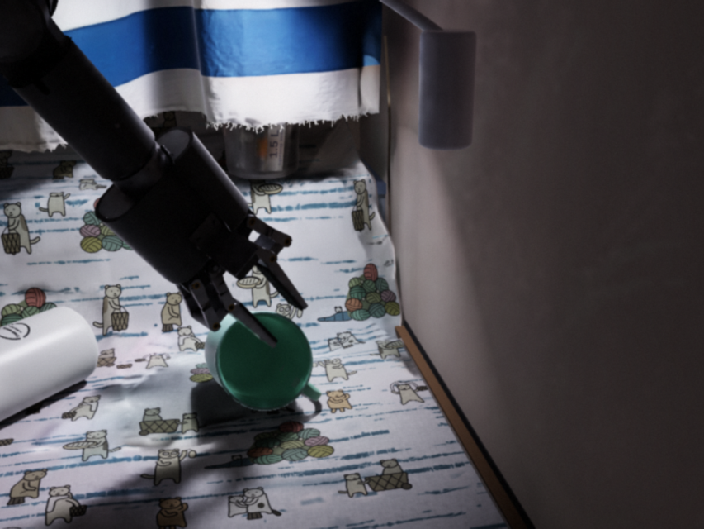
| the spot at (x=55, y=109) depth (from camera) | 51.9 centimetres |
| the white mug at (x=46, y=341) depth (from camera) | 76.0 centimetres |
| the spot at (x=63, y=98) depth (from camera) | 51.6 centimetres |
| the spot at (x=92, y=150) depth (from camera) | 54.6 centimetres |
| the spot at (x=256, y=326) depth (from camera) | 70.0 centimetres |
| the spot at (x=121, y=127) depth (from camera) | 54.6 centimetres |
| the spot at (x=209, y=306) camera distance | 65.4 centimetres |
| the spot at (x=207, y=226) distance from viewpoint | 61.7 centimetres |
